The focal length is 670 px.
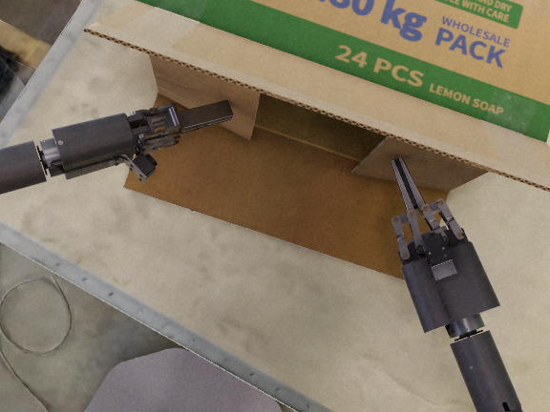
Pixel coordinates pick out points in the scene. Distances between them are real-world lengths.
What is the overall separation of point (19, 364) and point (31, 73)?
0.706 m

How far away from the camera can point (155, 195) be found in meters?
0.922

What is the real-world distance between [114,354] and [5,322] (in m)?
0.263

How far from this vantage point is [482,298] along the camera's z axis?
2.446 feet

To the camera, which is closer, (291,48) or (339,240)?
(291,48)

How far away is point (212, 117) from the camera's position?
80.2cm

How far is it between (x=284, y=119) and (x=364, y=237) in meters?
0.203

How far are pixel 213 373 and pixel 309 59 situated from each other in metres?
1.056

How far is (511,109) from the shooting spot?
678mm

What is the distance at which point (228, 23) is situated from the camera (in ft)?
2.185

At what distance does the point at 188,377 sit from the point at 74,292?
1.120ft

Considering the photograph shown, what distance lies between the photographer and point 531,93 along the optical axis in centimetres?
68.3

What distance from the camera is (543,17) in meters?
0.697

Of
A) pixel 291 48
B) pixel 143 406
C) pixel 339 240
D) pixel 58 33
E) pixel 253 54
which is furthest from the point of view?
pixel 58 33

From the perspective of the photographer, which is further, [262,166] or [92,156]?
[262,166]

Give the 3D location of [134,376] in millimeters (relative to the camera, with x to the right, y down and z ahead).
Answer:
(-323, 391, 1543)

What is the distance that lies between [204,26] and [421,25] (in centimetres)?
22.1

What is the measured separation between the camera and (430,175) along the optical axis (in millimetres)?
881

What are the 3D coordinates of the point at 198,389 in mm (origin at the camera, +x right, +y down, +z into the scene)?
(-177, 424, 1551)

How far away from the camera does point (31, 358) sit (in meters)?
1.574

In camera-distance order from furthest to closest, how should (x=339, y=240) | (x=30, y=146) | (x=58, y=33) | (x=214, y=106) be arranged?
(x=58, y=33), (x=339, y=240), (x=214, y=106), (x=30, y=146)

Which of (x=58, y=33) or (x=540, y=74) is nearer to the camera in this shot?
(x=540, y=74)

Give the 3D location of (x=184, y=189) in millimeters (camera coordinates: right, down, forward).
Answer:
(-124, -23, 926)
